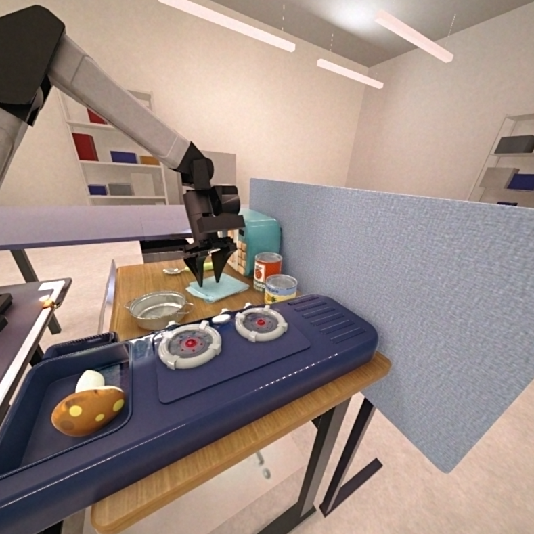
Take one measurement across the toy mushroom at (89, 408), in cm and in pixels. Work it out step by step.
True span ≈ 4.9 cm
Opposite edges: (71, 394), (108, 424)
Span in the image = sqrt((108 - 71)^2 + (424 - 394)^2) = 48 px
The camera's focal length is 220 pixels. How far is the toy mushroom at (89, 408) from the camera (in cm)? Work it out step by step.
Distance from the camera = focal length * true span / span in the image = 220 * 4.9 / 48 = 22.5 cm
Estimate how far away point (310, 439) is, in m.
0.879
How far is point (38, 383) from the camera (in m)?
0.252
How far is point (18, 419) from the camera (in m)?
0.212
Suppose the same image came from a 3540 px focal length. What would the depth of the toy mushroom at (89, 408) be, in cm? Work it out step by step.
Distance from the camera = focal length * true span / span in the image = 3540 * 4.9 / 48 = 361.4 cm
